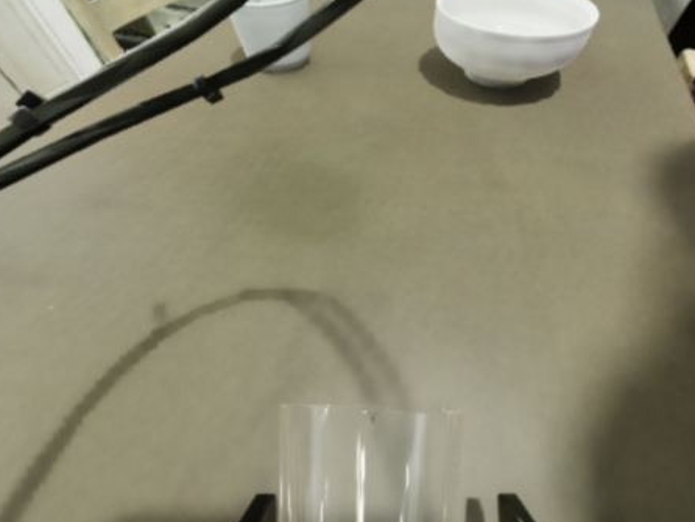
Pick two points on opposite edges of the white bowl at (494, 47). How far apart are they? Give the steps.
Actual size ≈ 14.7 cm
Edges: (435, 34), (590, 34)
Size in the image = 590 - 435 = 155 px
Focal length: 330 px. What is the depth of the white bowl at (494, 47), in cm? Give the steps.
Depth = focal length * actual size / size in the image = 330 * 14.7 / 155 = 31.3 cm
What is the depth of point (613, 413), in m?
0.171
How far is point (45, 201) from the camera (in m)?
0.263
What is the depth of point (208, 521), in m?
0.145
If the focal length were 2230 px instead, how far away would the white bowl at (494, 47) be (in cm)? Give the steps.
Depth = focal length * actual size / size in the image = 2230 * 14.7 / 155 = 211.5 cm
